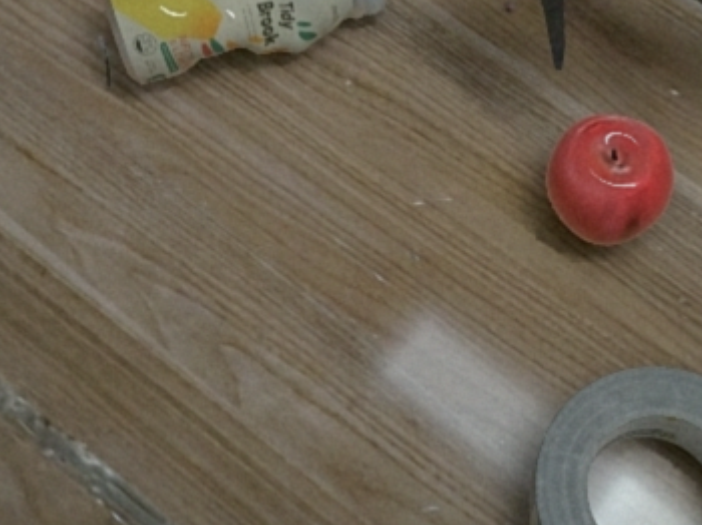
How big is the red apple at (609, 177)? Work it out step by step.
Physical span ≈ 7.5 cm
Opposite edges: (609, 114), (609, 244)
Span in the image = 244 − 114 = 130 px
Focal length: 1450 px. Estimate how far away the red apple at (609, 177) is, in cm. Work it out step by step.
Distance from the camera = focal length × physical span ÷ span in the image = 1450 × 7.5 ÷ 130 = 83.7 cm
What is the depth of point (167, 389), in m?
0.842
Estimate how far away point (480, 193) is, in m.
0.889
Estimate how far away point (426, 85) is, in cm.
92.5
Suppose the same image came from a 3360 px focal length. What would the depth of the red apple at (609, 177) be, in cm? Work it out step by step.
Distance from the camera = focal length × physical span ÷ span in the image = 3360 × 7.5 ÷ 130 = 193.8 cm
